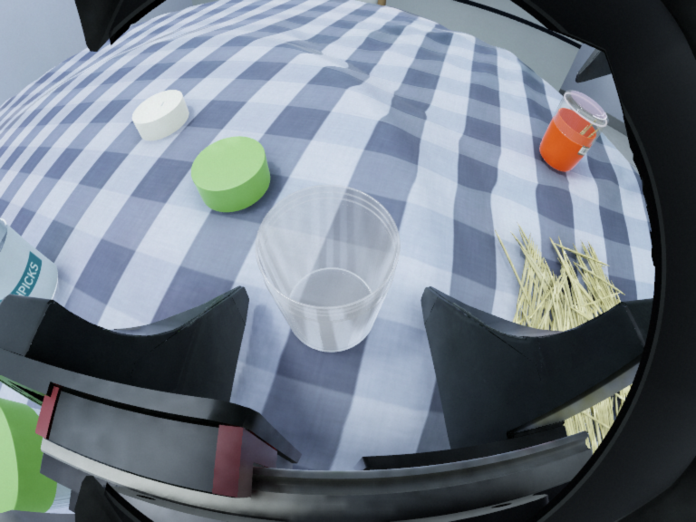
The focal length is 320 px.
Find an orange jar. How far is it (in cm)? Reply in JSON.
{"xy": [561, 146], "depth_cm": 23.7}
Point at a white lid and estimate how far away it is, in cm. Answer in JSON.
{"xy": [171, 105], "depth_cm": 21.9}
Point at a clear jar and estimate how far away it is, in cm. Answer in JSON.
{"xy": [328, 241], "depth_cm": 14.9}
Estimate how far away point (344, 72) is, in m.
0.277
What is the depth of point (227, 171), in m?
0.179
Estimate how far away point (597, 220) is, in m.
0.238
